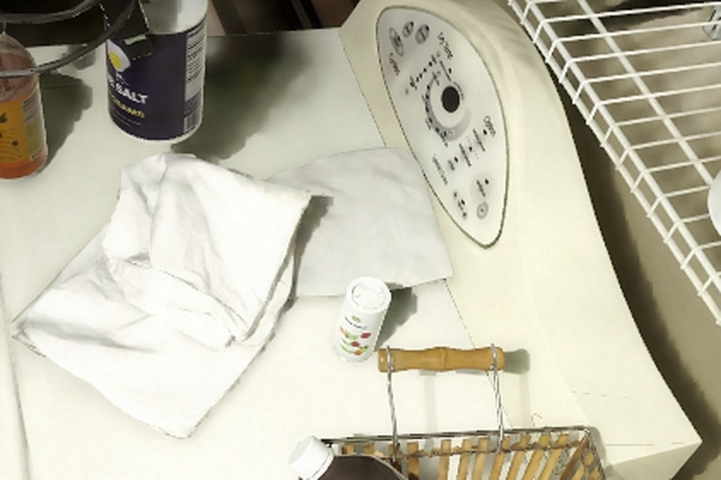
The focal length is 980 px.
| the white cloth located at [168, 253] width across | 19.0 centimeters |
